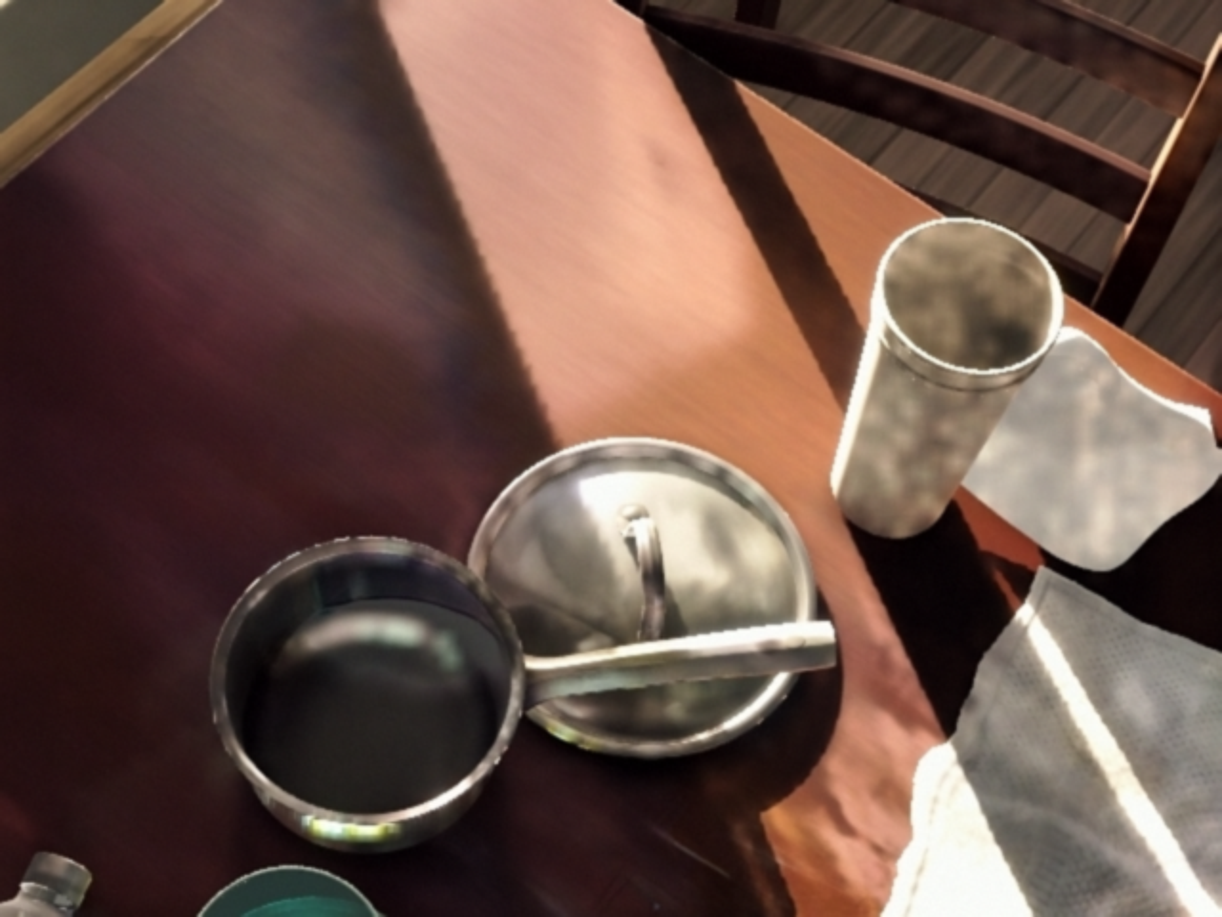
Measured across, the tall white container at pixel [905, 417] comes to 8 cm.
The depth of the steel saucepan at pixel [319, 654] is 110 cm.
